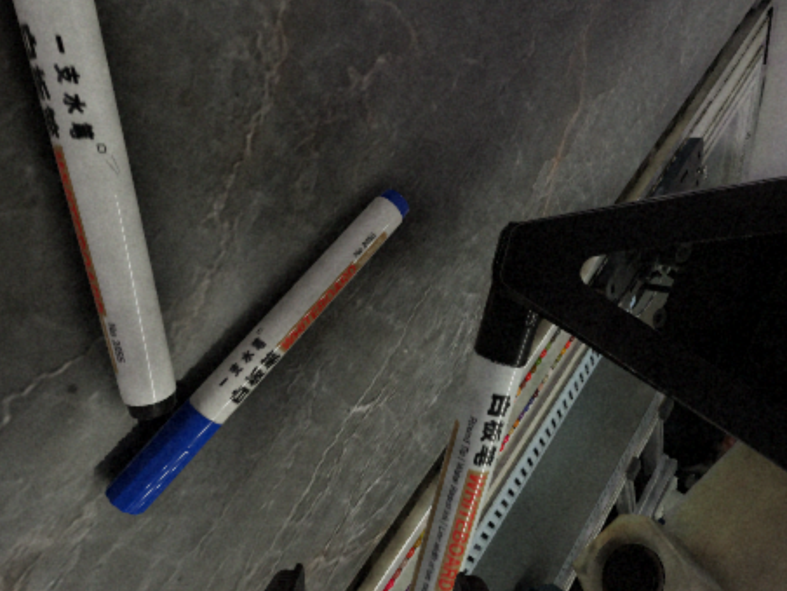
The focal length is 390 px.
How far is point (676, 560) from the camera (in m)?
0.105
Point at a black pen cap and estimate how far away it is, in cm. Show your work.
Position in the image: (497, 339)
Opposite edges: (497, 362), (515, 302)
Size in the image = sqrt((515 - 497)^2 + (362 - 302)^2) = 63 px
Real size ≈ 1.5 cm
Distance from the camera = focal length * real size / size in the image = 390 * 1.5 / 63 = 9.3 cm
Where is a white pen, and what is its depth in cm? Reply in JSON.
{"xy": [67, 47], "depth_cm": 8.0}
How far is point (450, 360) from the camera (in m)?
0.226
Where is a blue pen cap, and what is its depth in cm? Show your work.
Position in the image: (126, 489)
Opposite edges: (144, 444), (177, 474)
Size in the image = sqrt((177 - 144)^2 + (474 - 444)^2) = 45 px
Real size ≈ 1.4 cm
Distance from the camera = focal length * real size / size in the image = 390 * 1.4 / 45 = 12.1 cm
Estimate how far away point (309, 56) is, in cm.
12.4
